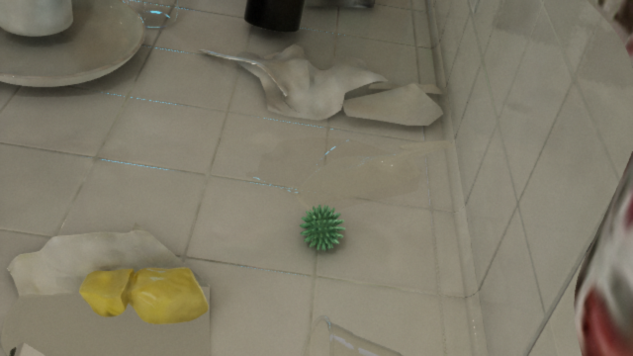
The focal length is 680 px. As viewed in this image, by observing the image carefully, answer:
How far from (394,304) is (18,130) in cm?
40.7

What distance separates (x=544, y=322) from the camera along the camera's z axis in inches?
17.36

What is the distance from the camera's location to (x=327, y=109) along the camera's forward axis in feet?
2.550

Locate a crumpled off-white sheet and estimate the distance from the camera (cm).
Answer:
[318, 94], 78.4 cm

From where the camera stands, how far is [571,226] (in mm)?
423

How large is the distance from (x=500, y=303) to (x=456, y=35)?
0.412m

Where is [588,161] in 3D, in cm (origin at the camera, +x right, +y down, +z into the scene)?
(16.4, -1.0, 41.2)

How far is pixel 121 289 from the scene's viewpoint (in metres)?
0.511

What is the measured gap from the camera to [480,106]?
26.65 inches

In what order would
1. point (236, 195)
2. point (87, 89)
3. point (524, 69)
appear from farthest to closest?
point (87, 89)
point (236, 195)
point (524, 69)

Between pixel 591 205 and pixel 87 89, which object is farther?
pixel 87 89

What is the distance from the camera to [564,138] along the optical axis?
1.491 ft

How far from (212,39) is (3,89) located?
26.1 cm

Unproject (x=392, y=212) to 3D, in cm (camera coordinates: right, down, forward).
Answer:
(7.4, 3.3, 66.9)

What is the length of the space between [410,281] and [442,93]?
0.308 m

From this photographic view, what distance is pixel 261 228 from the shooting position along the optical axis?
2.051 ft

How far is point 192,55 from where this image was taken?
2.744 ft

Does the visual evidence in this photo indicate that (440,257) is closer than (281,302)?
No
